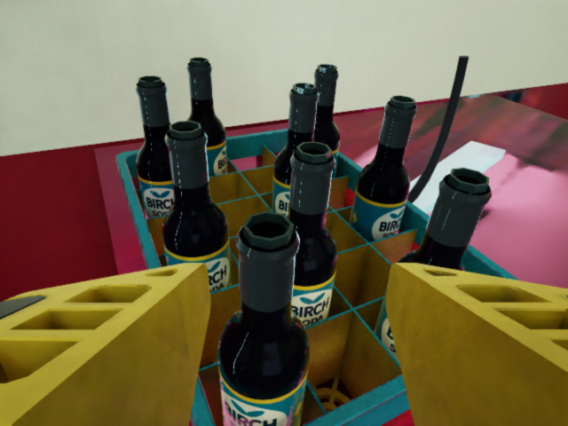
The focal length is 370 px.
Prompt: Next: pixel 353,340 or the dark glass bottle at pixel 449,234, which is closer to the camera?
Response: dark glass bottle at pixel 449,234

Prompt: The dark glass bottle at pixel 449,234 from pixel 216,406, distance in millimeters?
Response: 204

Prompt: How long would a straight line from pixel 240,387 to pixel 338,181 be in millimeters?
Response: 324

